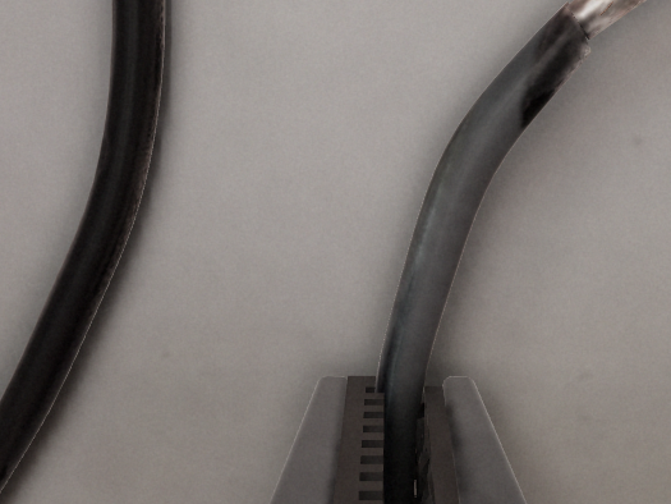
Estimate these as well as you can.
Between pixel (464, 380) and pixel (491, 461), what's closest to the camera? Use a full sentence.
Of pixel (464, 380) and pixel (491, 461), the one in front from the camera's view is pixel (491, 461).
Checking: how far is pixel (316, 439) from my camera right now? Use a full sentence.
The photo places pixel (316, 439) at a depth of 11.0 cm.
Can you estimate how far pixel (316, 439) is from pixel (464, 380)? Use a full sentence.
From pixel (464, 380) to pixel (316, 439) it is 2.4 cm.
